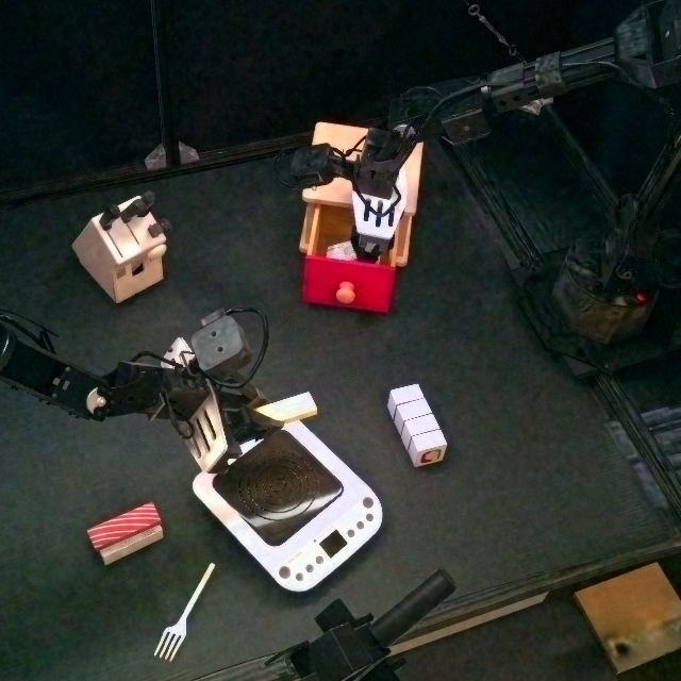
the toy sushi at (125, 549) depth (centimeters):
107.9
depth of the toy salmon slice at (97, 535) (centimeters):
106.9
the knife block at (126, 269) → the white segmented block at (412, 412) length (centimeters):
40.4
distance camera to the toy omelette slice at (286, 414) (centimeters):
108.4
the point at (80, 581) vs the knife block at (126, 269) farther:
knife block at (126, 269)
